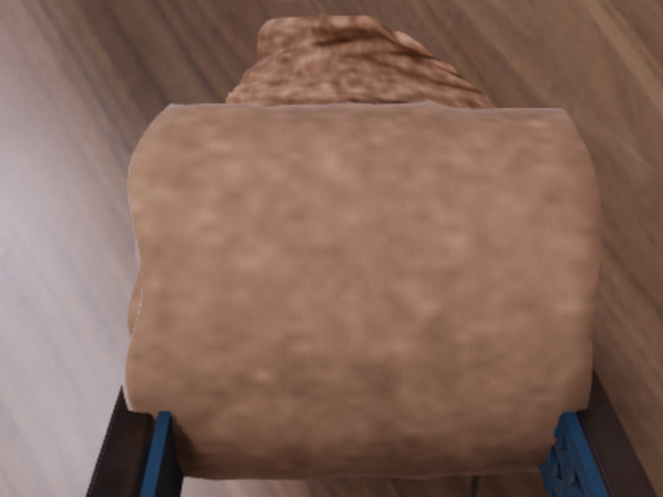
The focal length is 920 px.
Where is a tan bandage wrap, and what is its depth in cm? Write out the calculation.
Location: (260, 308)
Edges: (135, 244), (600, 255)
Apparent span = sqrt((600 - 135)^2 + (255 - 244)^2) = 465 px
Real span: about 7.1 cm
Depth = focal length * real span / apparent span = 920 * 7.1 / 465 = 14.0 cm
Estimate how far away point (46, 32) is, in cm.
29.9
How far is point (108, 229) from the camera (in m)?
0.28
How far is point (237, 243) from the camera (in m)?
0.14
